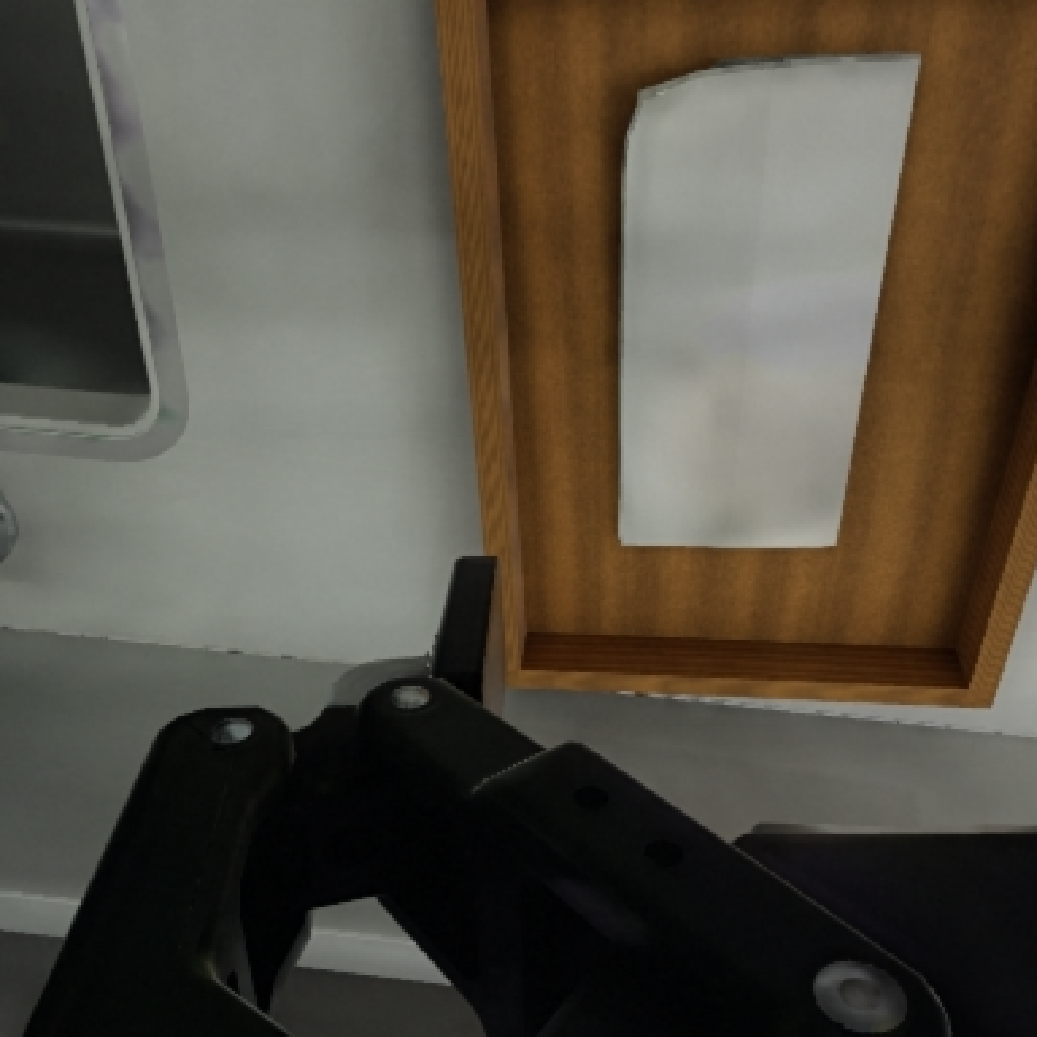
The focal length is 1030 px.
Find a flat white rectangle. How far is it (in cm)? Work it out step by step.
Position in the image: (765, 395)
Endpoints: (621, 297), (877, 302)
Span in pixels = sqrt((877 - 621)**2 + (302 - 297)**2) = 256 px
Physical span ~ 6.3 cm
Depth = focal length * physical span / span in pixels = 1030 * 6.3 / 256 = 25.3 cm
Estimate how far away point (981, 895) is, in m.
0.087
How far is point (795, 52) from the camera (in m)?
0.223
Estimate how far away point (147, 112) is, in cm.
25.2
